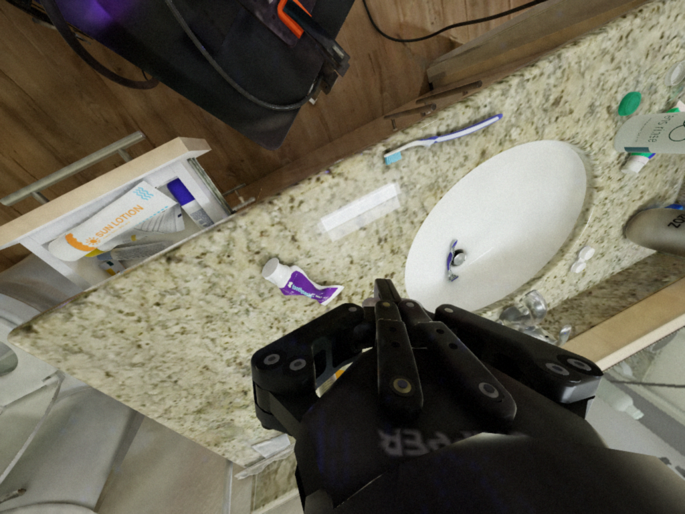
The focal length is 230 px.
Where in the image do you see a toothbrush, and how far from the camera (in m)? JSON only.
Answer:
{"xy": [389, 158], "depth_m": 0.307}

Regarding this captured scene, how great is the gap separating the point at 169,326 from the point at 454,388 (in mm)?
408

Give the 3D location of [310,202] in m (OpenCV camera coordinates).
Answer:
(-0.045, -0.076, 0.317)

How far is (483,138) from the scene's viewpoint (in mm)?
340

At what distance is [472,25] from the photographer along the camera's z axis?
99.4cm

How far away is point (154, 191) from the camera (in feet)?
1.078

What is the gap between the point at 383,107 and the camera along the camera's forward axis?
1046 millimetres

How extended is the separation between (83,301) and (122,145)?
21.2 cm

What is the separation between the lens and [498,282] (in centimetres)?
59.7

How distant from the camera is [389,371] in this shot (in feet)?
0.231

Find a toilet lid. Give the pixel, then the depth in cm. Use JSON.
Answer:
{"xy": [15, 436], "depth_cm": 64.7}

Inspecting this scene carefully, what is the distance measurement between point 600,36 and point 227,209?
0.602m

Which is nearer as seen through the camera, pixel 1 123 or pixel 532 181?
pixel 532 181

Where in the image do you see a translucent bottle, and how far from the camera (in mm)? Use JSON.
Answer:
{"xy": [643, 140], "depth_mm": 367}

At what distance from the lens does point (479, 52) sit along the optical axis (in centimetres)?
76.5

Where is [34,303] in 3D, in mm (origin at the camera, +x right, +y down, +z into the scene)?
(-1014, 153, 750)

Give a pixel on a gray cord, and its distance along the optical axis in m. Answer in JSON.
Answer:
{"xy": [250, 96], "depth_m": 0.319}

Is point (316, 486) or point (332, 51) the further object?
point (332, 51)

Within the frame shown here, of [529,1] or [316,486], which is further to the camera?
[529,1]

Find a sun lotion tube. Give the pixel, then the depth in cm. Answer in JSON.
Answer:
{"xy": [126, 216], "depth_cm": 32.0}

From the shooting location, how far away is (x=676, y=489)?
30 mm

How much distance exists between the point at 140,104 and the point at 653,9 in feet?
4.303
